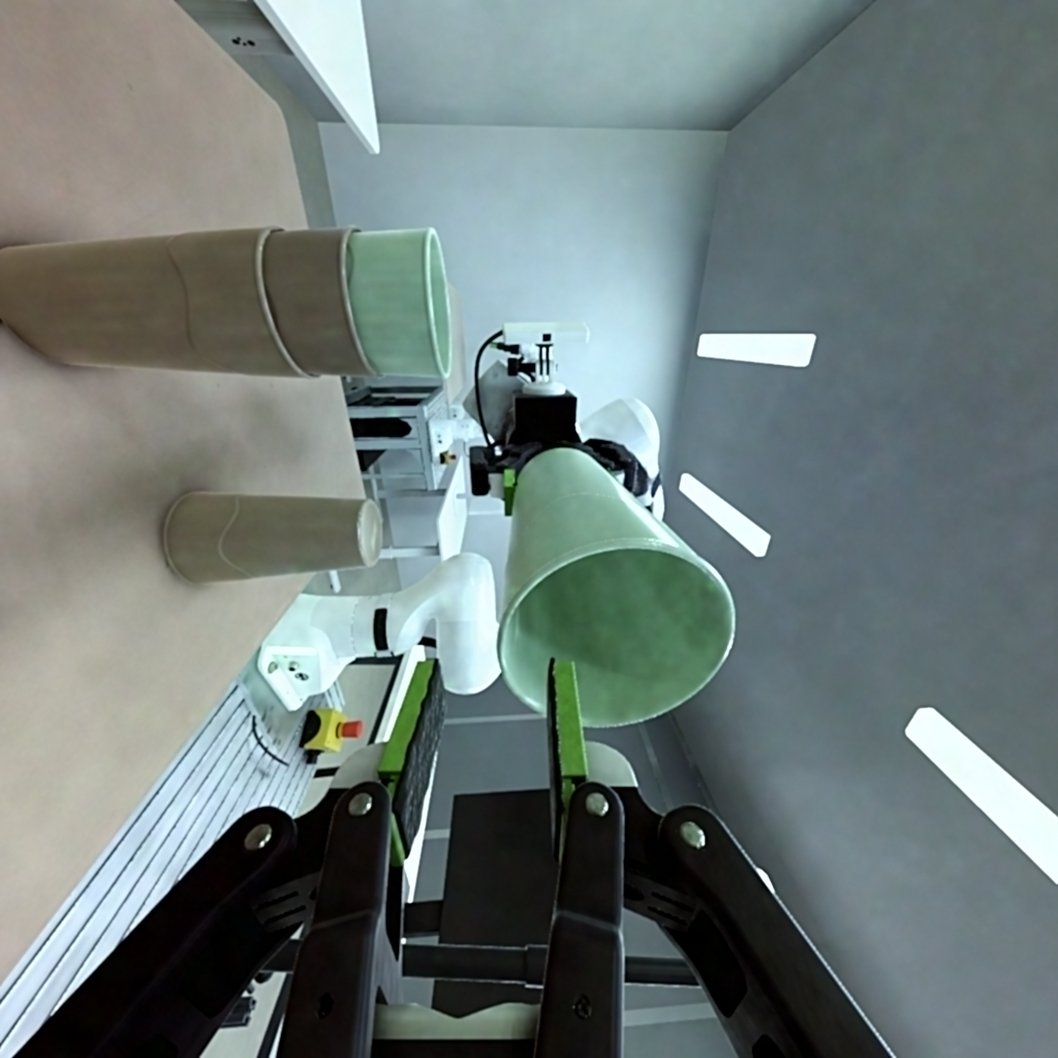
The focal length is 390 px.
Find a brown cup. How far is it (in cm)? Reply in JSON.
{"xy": [162, 283], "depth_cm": 22.3}
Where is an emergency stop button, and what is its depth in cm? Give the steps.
Location: (321, 732)
Endpoints: (315, 708), (338, 751)
Apparent span = √((338 − 315)² + (751 − 708)²) = 49 px
Physical span ≈ 10.5 cm
Depth = focal length × physical span ÷ apparent span = 390 × 10.5 ÷ 49 = 83.6 cm
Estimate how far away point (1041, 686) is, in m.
1.212
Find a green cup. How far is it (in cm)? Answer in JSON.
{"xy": [628, 632], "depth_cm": 20.1}
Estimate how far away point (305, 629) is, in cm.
67.5
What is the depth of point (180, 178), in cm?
36.6
